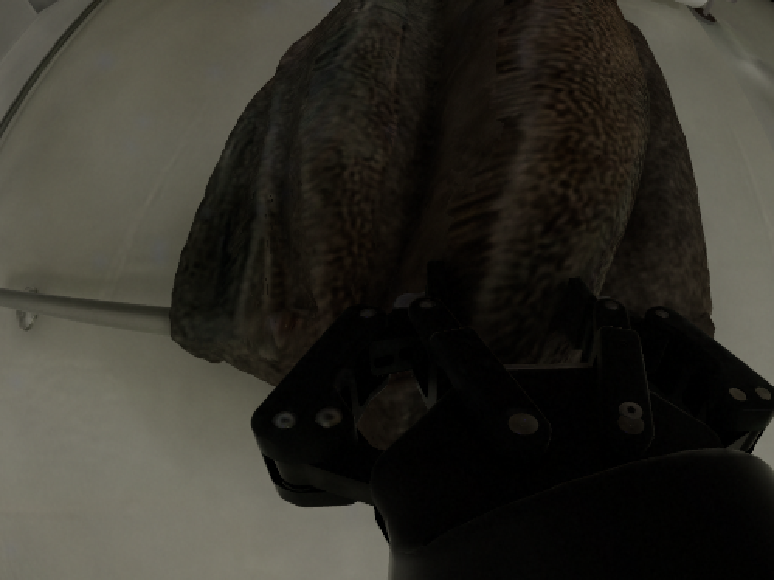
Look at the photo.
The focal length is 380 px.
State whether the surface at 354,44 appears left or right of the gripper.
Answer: left
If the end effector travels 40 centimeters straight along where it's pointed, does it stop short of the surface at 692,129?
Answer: No.
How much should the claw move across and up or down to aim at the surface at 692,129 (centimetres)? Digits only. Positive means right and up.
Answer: [28.1, 7.8]
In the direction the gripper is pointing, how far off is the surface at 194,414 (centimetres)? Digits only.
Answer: 2.9
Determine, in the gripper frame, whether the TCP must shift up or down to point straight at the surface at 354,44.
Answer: up
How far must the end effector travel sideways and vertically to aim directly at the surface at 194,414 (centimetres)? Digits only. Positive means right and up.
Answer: [-21.9, -13.3]
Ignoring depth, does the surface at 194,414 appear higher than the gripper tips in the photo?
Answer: No.
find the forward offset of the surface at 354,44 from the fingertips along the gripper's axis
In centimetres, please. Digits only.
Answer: 11.4
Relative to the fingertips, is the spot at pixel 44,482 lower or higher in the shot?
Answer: Lower.
